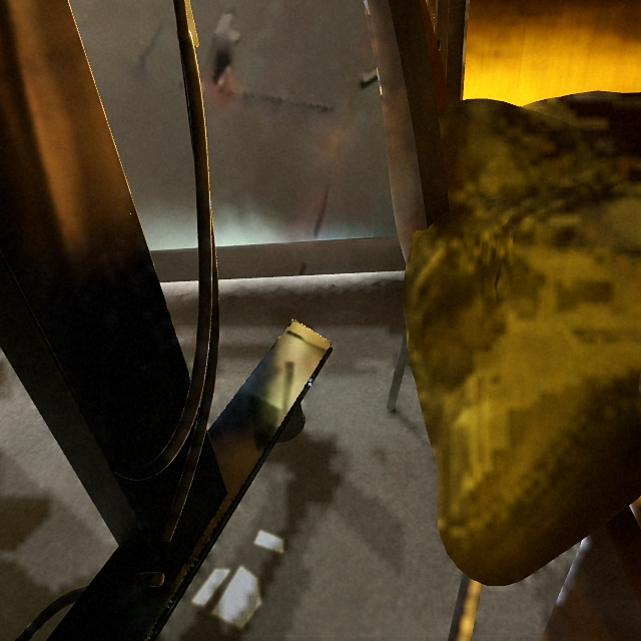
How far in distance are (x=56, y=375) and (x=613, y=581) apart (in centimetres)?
30.0

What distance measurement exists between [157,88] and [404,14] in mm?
990

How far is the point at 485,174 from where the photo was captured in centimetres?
21.5

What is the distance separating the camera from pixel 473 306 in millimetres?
156

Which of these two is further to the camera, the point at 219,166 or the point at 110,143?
the point at 219,166

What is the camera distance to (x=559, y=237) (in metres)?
0.16

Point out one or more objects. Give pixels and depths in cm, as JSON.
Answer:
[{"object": "wooden chair", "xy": [416, 155], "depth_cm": 19.2}]

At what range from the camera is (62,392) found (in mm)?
298

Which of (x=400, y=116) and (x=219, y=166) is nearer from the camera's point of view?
(x=400, y=116)

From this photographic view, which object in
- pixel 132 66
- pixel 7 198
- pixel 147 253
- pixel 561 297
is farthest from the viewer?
pixel 132 66

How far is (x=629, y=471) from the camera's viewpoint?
0.360 feet

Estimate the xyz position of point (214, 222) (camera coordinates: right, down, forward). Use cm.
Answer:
(-26.7, -24.7, 114.8)

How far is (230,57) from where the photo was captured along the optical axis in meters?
0.94

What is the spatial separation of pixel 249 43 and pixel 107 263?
31.93 inches

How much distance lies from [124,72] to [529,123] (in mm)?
997

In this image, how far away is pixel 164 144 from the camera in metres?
1.05

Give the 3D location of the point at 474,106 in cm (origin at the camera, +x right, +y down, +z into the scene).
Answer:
(8.7, -12.1, 25.6)

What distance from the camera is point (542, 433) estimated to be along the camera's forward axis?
0.383ft
